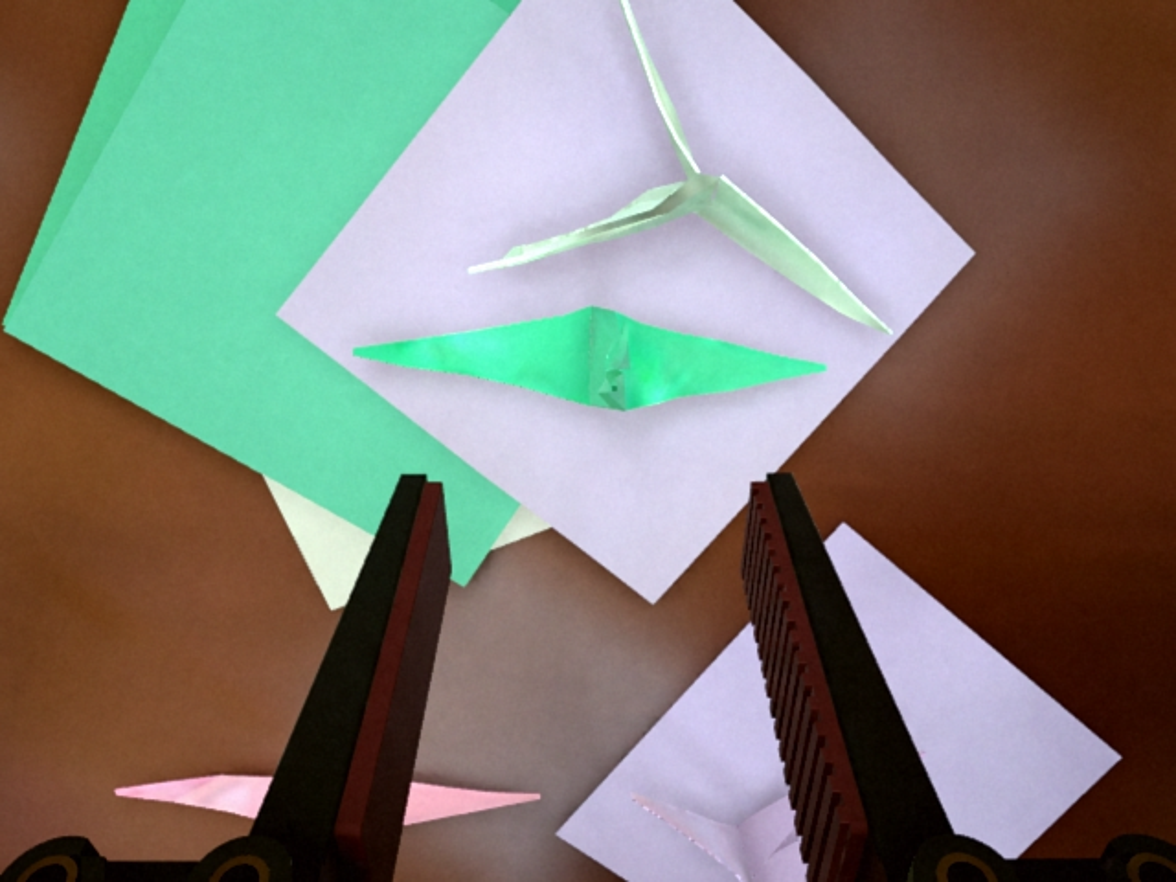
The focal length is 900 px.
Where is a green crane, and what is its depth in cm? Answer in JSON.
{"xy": [539, 355], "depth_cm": 25.9}
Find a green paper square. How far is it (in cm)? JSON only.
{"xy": [287, 89], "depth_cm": 23.9}
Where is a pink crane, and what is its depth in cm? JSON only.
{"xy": [248, 798], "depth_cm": 29.3}
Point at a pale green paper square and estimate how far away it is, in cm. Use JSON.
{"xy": [326, 533], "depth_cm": 27.5}
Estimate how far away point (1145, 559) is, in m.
0.31
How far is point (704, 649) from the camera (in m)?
0.30
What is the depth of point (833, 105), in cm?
25.4
